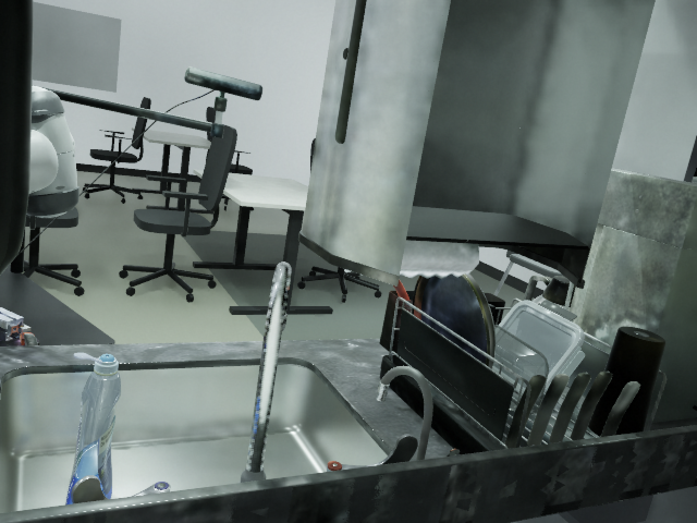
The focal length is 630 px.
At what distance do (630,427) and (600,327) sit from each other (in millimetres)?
320

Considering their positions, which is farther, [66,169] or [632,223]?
[632,223]

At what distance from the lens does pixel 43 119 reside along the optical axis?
1005mm

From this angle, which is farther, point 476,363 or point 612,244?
point 612,244

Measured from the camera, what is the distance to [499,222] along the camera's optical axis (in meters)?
0.810

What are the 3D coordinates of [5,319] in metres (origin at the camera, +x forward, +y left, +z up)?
(1.321, 0.721, -0.123)

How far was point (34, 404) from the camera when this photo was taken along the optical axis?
103.3 cm

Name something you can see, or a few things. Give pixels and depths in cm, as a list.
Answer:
- faucet (274,320): 66.6 cm

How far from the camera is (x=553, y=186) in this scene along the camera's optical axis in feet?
2.777

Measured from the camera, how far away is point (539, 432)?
35.53 inches

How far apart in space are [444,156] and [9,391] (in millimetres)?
770

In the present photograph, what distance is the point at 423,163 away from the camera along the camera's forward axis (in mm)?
828

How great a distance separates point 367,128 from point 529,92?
34.8 centimetres

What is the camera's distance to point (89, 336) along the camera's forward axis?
1.447 metres

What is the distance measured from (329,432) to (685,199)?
0.745 m

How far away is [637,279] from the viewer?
1163 millimetres

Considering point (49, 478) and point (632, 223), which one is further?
point (632, 223)

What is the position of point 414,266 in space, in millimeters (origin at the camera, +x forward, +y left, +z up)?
(827, -87, -6)
